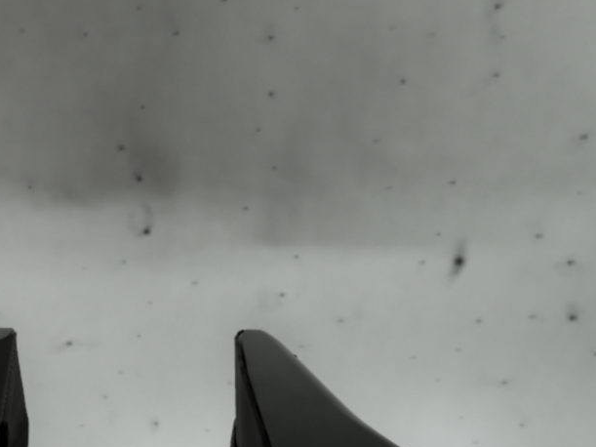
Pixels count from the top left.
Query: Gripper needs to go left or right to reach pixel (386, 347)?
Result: Right.
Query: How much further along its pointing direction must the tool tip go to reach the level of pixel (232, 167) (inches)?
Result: 1.3 in.
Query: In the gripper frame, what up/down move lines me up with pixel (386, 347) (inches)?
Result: Down by 0.4 in.
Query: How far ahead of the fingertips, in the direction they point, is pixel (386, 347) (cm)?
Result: 2.1 cm.
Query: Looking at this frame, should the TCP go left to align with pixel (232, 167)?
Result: No.
